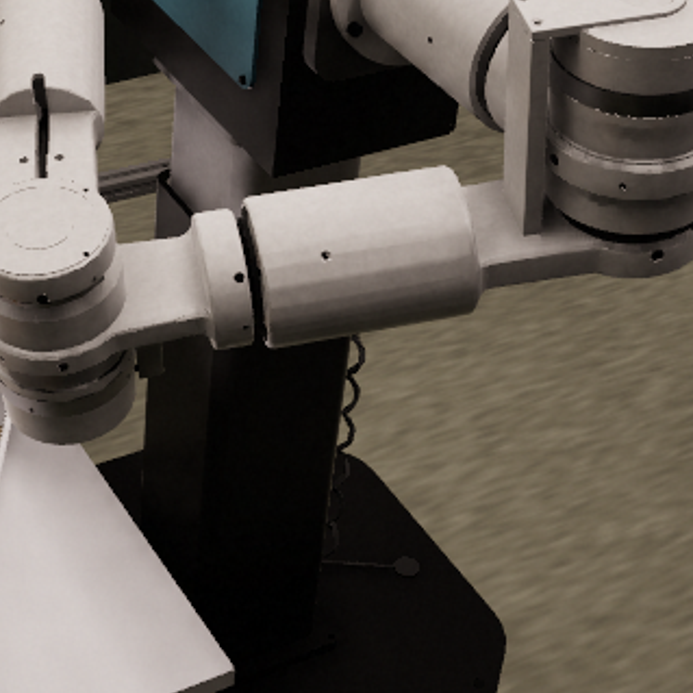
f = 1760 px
Tell me how far into the scene the point at <576, 316> sits, measured from the camera.
2.74 m
I'd like the distance from the camera to the point at <35, 583>.
1.41 m
What is the depth value of the point at <498, 318>?
2.71 m
I'd like to know the distance between the point at <250, 98> and the point at <79, 631>.
0.43 m
Which has more distance from the camera: the point at <79, 631> or the point at <672, 242>?
the point at <79, 631>
For this image, is the point at <9, 70> less than 0.4 m away from the camera? Yes or no?
no
Along the viewing direction, how far away is the point at <250, 98>?
1.30 m
How far is the point at <672, 242> from the point at <9, 70>?
0.42 m
